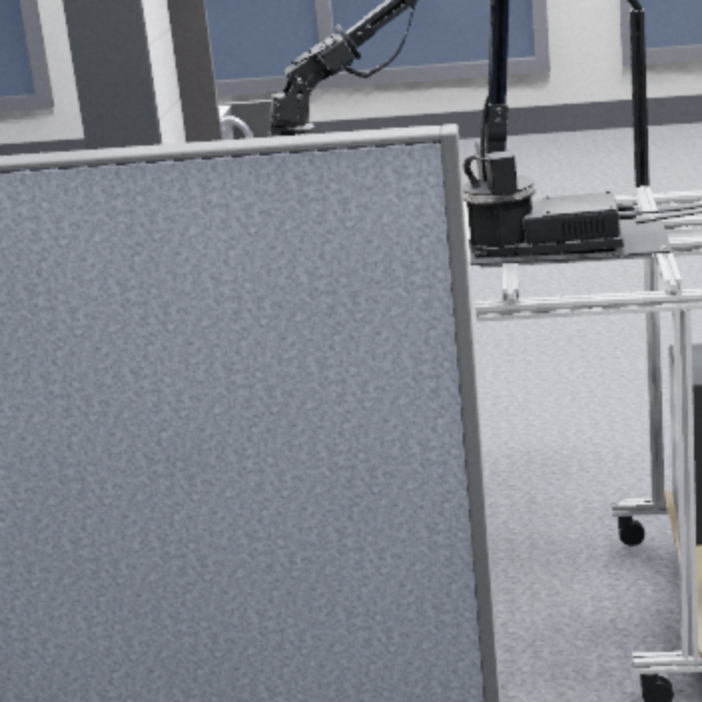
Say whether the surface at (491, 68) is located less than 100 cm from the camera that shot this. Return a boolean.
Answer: False
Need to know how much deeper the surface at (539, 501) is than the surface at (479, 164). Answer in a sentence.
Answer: It's 64 cm farther away.
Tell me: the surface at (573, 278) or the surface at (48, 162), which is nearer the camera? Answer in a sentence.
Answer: The surface at (48, 162) is nearer.
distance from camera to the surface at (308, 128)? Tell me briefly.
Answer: Approximately 180 cm.
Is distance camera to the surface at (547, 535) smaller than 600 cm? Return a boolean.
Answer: True
